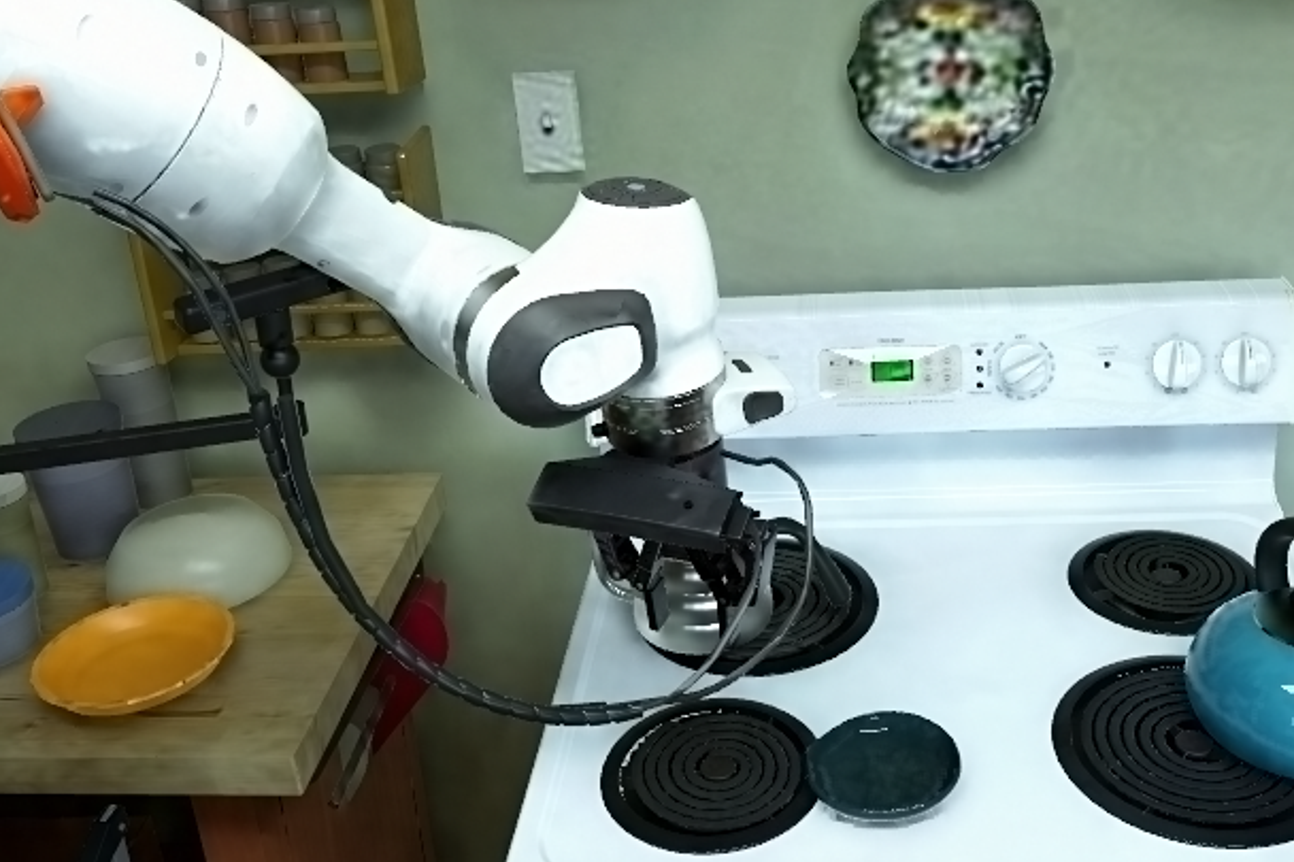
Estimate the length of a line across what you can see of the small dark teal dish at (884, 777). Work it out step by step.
Actual size ≈ 13.0 cm
Edges: (804, 766), (961, 766)
Size in pixels = 961 - 804 = 157 px
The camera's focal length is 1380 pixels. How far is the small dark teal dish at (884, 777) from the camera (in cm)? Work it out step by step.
Depth = focal length * actual size / size in pixels = 1380 * 13.0 / 157 = 114.3 cm
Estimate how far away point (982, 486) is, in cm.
156.2
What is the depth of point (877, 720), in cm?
120.8
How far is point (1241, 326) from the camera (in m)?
1.45
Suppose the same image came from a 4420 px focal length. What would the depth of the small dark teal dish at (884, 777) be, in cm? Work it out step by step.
Depth = focal length * actual size / size in pixels = 4420 * 13.0 / 157 = 366.0 cm
